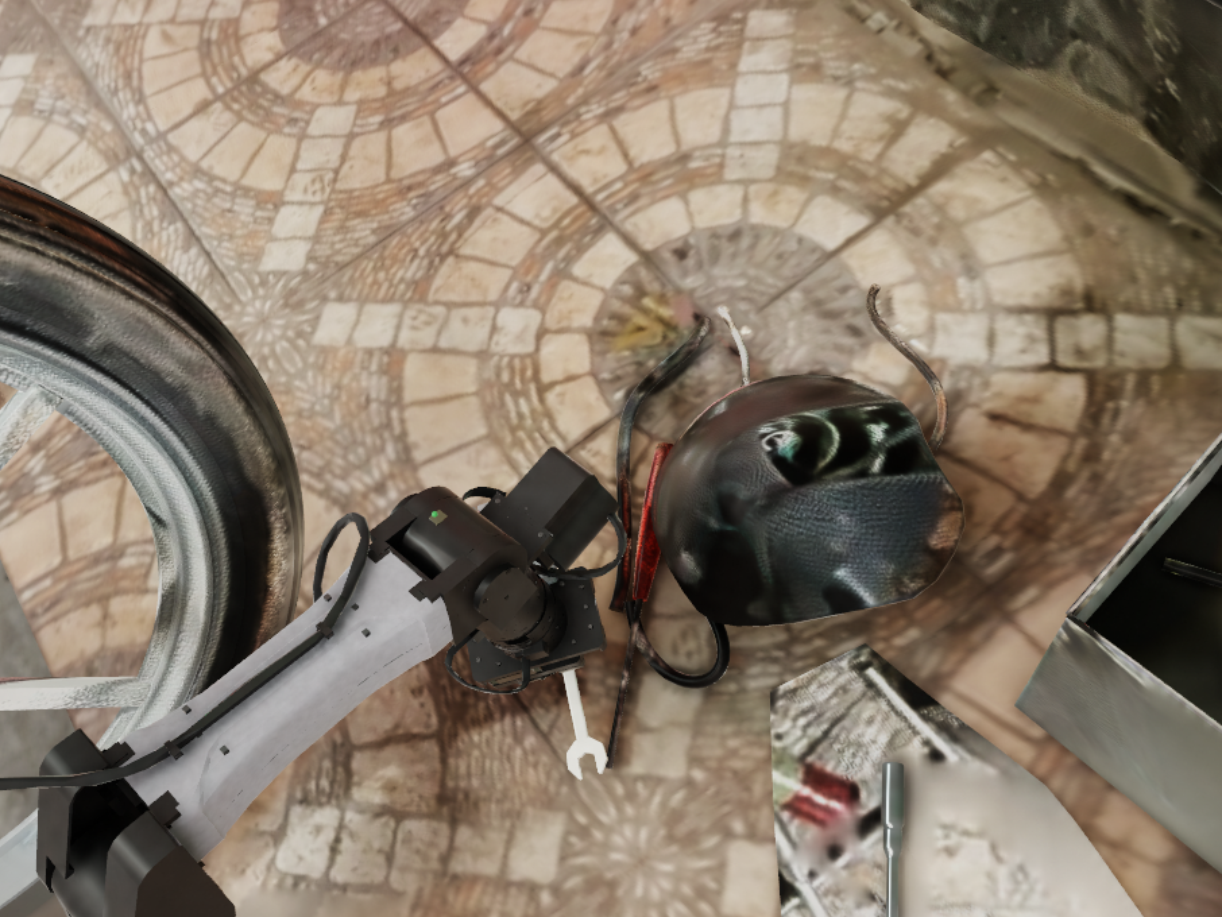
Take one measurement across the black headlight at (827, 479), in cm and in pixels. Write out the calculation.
Real span: about 25.7 cm
Opposite edges: (651, 506), (937, 463)
Span in pixels = sqrt((937 - 651)^2 + (506 - 463)^2) = 289 px
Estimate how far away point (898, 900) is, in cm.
83.1
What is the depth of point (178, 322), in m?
0.697
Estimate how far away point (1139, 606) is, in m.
0.795
